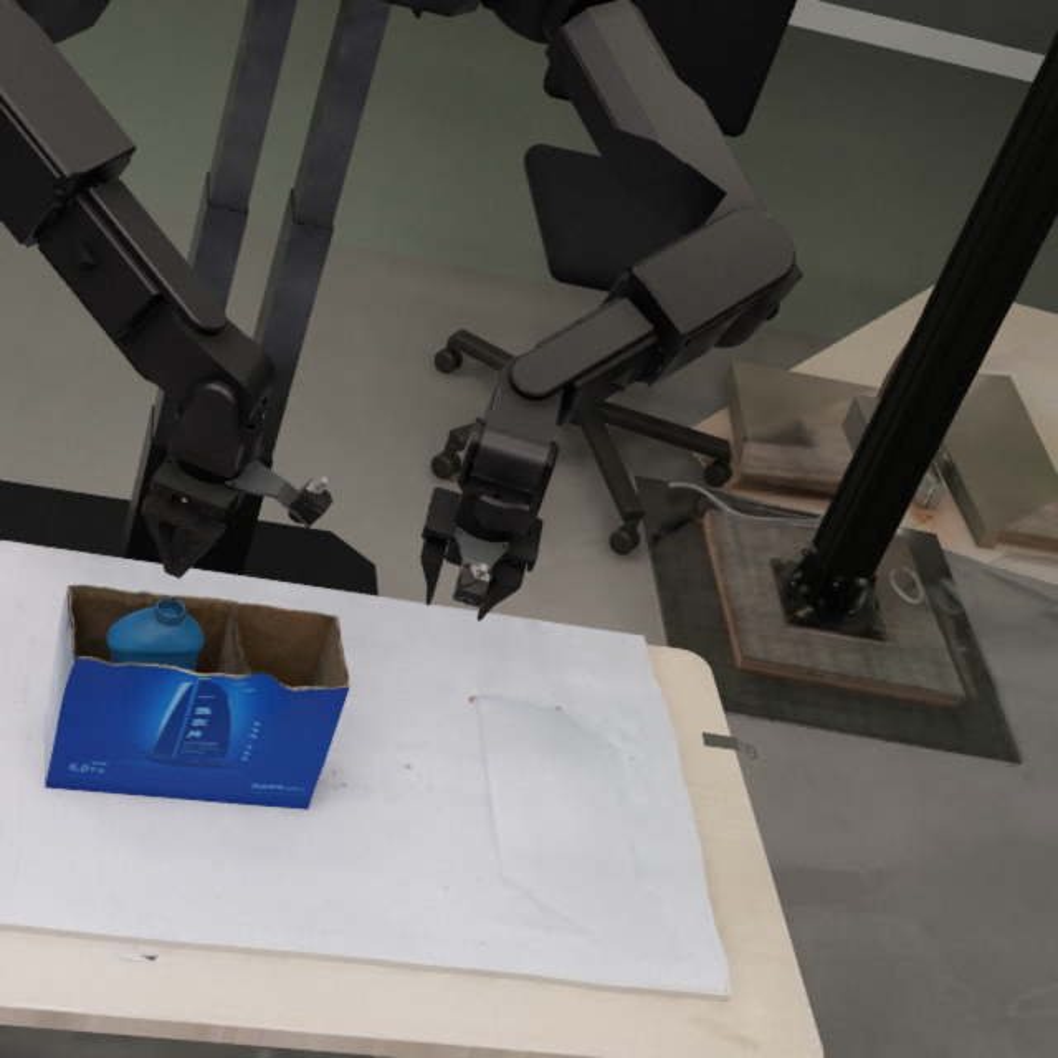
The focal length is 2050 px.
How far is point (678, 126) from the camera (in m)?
1.913
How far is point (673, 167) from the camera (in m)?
1.913
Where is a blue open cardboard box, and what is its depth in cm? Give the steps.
Location: (252, 701)
Edges: (49, 684), (340, 715)
Size in pixels = sqrt((340 - 49)**2 + (715 - 684)**2) = 293 px
Real size ~ 25.8 cm
Depth = focal length * real size / size in pixels = 2050 * 25.8 / 293 = 180.5 cm
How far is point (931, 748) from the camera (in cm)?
336.4
